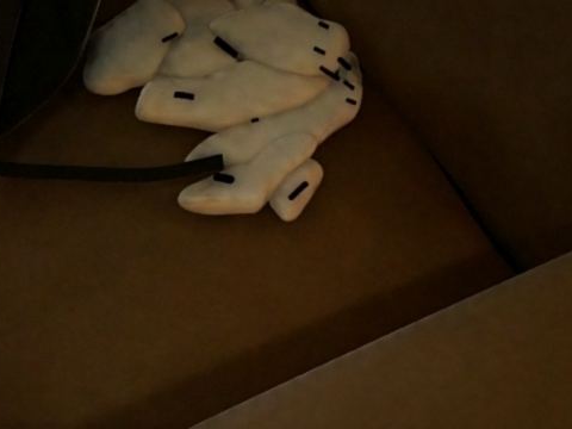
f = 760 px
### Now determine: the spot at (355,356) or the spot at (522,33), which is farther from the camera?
spot at (522,33)

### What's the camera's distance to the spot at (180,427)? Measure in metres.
0.623

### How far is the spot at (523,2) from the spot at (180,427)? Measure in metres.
0.445

